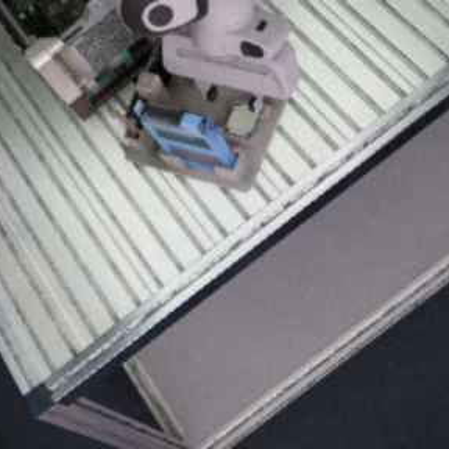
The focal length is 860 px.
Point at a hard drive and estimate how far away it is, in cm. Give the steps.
Location: (175, 137)
Endpoints: (145, 126), (232, 148)
Apparent size = sqrt((232 - 145)^2 + (148 - 126)^2) = 90 px
True size: about 12.6 cm
Distance = focal length * true size / apparent size = 860 * 12.6 / 90 = 120.4 cm
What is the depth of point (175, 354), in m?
1.951
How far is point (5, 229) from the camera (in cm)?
140.5
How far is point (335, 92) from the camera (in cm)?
126.8
